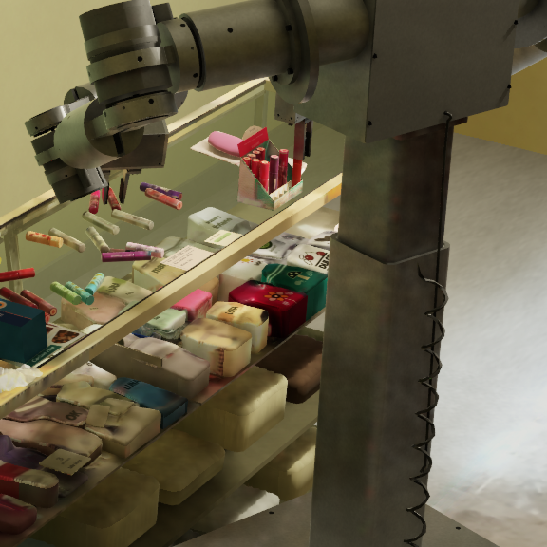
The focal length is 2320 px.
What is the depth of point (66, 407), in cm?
402.5
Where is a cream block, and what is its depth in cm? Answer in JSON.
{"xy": [212, 348], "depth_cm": 422.6}
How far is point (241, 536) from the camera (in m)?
4.179
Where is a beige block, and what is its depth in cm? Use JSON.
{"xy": [124, 435], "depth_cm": 394.5}
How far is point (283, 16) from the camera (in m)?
3.468
